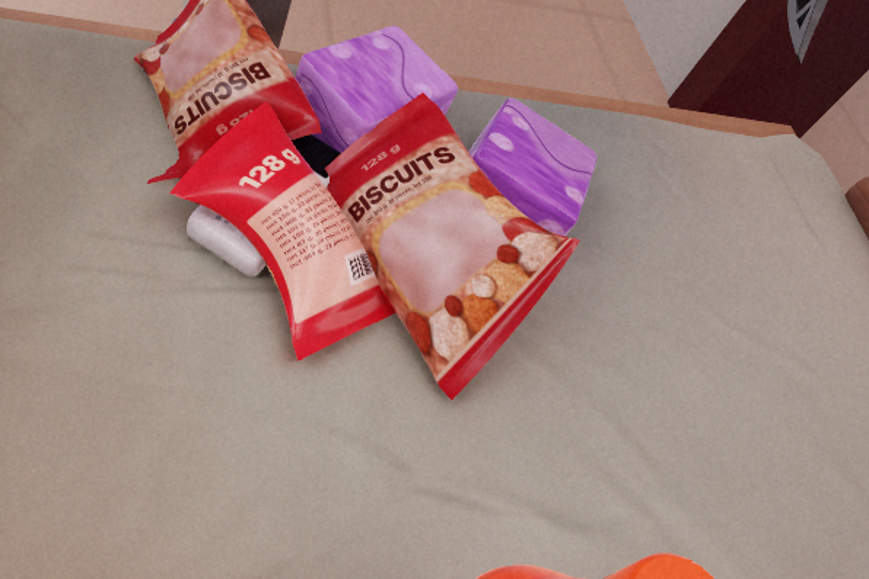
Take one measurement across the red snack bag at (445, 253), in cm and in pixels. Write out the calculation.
Physical size: about 20.2 cm
Endpoints: (341, 154), (519, 323)
Size in the image = sqrt((519 - 341)^2 + (323 - 154)^2) = 245 px
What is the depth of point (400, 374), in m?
0.62
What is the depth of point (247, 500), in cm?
52.6
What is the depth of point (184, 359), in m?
0.57
